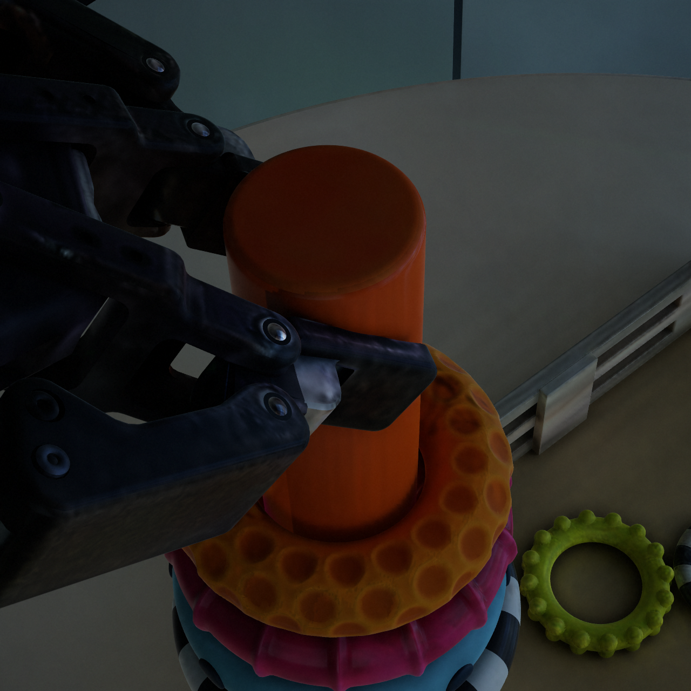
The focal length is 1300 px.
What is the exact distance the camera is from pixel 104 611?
590 millimetres

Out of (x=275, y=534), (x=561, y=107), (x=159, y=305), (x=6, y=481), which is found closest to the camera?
(x=6, y=481)

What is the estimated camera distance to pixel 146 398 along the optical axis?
236mm

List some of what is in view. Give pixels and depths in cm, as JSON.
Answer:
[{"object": "yellow-green ring", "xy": [616, 534], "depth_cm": 58.5}, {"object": "orange cylinder", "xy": [327, 256], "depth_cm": 24.5}, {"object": "orange ring", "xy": [392, 571], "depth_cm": 30.8}]

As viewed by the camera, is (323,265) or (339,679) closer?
(323,265)

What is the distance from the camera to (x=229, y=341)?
0.22 metres

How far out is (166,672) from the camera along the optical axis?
57.2cm

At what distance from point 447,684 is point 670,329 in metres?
0.34

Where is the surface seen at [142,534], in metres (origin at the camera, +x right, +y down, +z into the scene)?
(-0.032, 0.029, 0.202)

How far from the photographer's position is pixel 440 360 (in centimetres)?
34.4

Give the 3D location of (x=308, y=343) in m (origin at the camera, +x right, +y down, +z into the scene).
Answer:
(-0.007, 0.000, 0.240)

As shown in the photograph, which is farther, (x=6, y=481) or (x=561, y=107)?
(x=561, y=107)

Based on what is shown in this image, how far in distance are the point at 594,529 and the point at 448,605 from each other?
10.74 inches

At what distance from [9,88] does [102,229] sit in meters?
0.03

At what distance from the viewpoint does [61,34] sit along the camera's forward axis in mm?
259

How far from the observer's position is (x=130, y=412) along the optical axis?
0.767 ft

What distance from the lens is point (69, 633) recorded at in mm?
585

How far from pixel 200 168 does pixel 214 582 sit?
107mm
